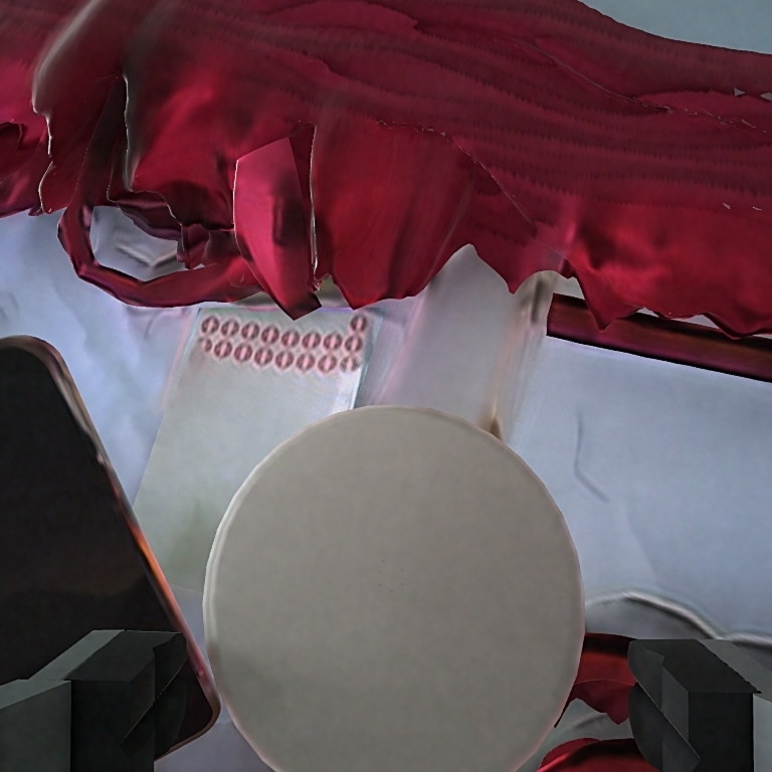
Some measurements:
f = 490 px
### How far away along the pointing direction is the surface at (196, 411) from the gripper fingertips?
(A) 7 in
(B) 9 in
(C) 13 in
(B)

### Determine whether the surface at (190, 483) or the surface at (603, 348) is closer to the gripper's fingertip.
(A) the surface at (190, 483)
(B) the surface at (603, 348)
(A)

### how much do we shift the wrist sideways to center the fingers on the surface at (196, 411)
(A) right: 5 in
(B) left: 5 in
(B)

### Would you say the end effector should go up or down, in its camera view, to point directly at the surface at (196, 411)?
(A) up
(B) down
(A)

